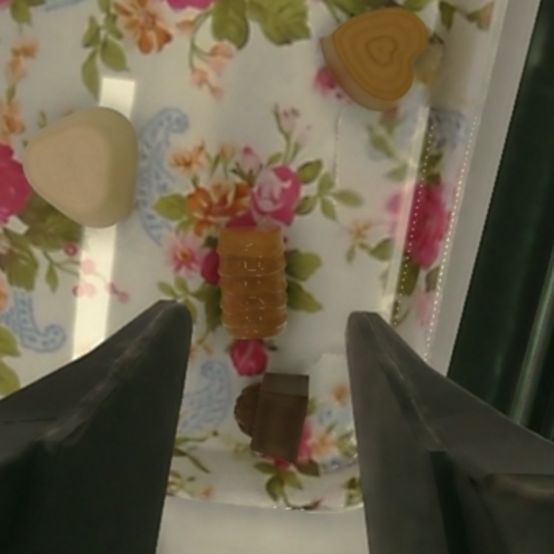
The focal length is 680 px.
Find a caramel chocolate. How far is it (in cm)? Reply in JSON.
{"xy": [263, 301], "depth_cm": 19.1}
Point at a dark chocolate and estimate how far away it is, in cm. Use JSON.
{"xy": [275, 432], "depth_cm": 19.5}
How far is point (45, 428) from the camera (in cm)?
8.2
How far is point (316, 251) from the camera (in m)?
0.21
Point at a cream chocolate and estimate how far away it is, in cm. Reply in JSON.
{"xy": [75, 170], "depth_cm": 18.0}
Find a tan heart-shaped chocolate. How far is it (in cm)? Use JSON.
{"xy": [381, 76], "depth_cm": 18.0}
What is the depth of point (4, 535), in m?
0.07
